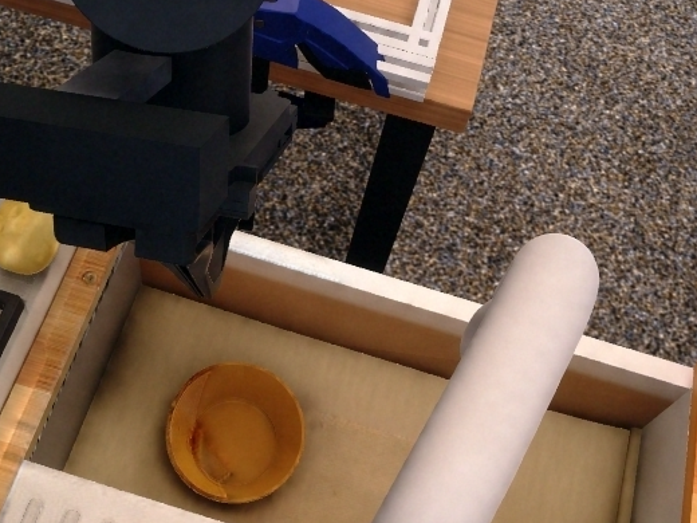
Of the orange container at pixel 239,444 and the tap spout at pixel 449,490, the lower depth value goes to the tap spout.
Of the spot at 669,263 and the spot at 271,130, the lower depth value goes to the spot at 271,130.
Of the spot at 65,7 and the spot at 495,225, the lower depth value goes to the spot at 65,7.
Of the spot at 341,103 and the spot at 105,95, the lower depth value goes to the spot at 105,95.
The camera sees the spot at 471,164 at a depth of 123.7cm.
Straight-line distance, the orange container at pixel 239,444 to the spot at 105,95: 33.3cm.
